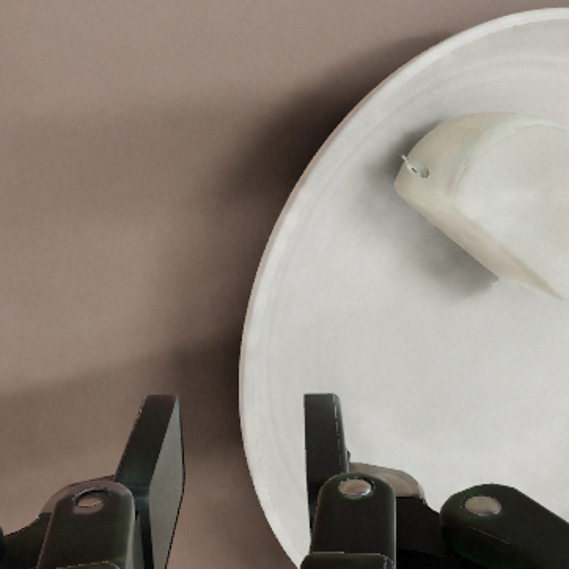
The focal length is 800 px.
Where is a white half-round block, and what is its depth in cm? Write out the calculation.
Pixel: (535, 228)
Edge pixels: (465, 251), (567, 127)
Apparent size = √((567 - 465)² + (251 - 127)²) = 161 px
Physical size ≈ 4.8 cm
Depth = focal length · physical size / apparent size = 800 · 4.8 / 161 = 23.9 cm
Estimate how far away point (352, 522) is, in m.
0.113
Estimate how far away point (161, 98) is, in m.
0.207
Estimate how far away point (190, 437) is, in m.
0.237
